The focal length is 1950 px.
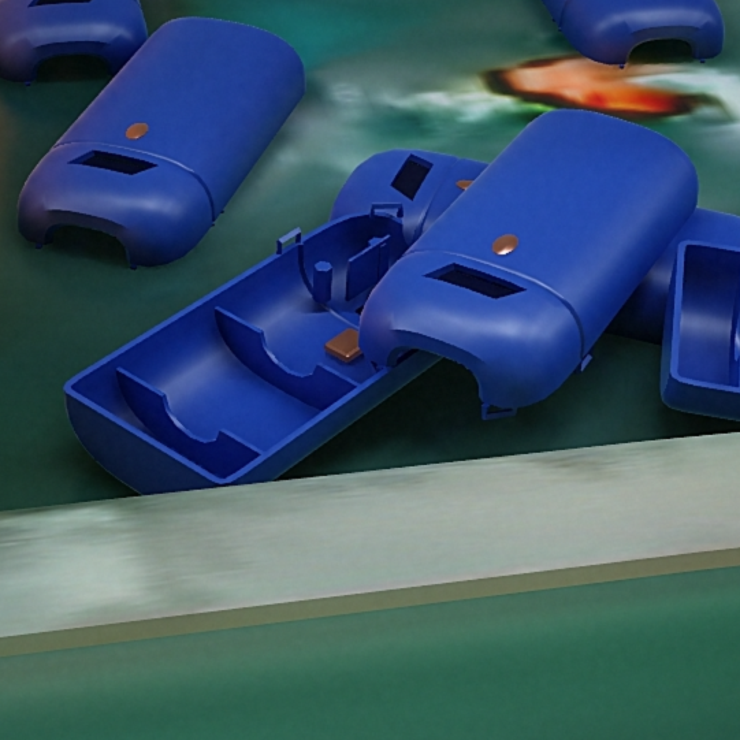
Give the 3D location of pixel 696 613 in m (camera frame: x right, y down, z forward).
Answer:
(0.049, 0.037, 0.295)

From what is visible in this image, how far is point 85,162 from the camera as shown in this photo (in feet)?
1.44

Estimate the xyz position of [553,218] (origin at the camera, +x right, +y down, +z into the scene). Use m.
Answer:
(0.037, -0.031, 0.396)

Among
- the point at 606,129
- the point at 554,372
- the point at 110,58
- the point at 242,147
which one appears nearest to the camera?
the point at 554,372

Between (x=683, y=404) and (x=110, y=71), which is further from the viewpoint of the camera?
(x=110, y=71)

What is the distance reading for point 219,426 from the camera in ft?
1.26

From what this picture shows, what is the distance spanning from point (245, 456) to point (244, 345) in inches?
1.50

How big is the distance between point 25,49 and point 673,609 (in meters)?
0.26

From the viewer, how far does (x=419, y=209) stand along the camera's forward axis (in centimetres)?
42.7

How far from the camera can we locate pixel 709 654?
0.29 m

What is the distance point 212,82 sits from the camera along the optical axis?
0.47 meters

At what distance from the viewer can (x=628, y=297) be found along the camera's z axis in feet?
1.32

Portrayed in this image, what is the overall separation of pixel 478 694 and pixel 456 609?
1.7 cm

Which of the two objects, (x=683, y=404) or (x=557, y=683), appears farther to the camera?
(x=683, y=404)

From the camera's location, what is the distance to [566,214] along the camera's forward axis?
1.304ft

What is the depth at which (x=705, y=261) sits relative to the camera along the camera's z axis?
1.336ft

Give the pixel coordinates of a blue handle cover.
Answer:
(519, 220)

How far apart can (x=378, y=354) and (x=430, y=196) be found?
0.210 feet
